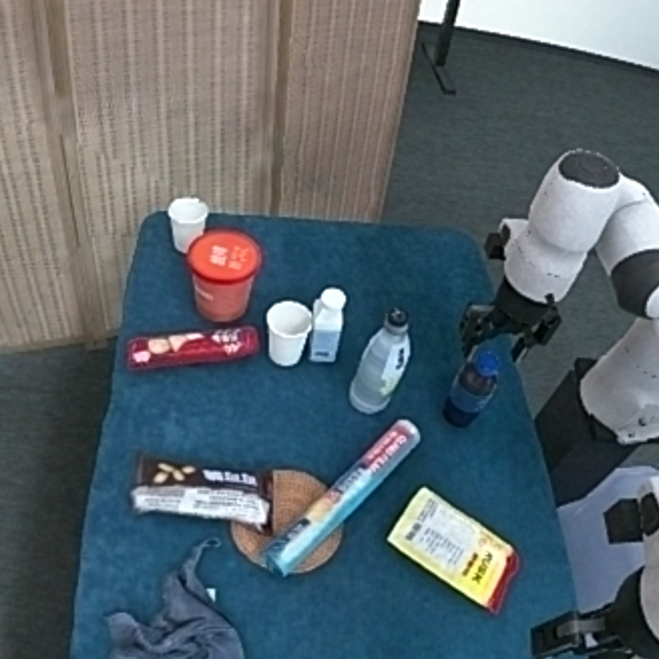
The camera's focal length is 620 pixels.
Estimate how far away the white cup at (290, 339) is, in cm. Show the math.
True size ≈ 10.4 cm
Edge pixels: (290, 301), (290, 365)
Apparent size = 365 - 301 = 64 px
Depth = focal length × true size / apparent size = 620 × 10.4 / 64 = 100.8 cm
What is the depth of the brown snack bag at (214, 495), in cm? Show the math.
True size ≈ 19.5 cm
Edge pixels: (135, 485), (273, 503)
Apparent size = √((273 - 135)² + (503 - 485)²) = 139 px
Depth = focal length × true size / apparent size = 620 × 19.5 / 139 = 87.0 cm
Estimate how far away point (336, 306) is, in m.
0.922
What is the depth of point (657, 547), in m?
0.320
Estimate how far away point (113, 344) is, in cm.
193.8
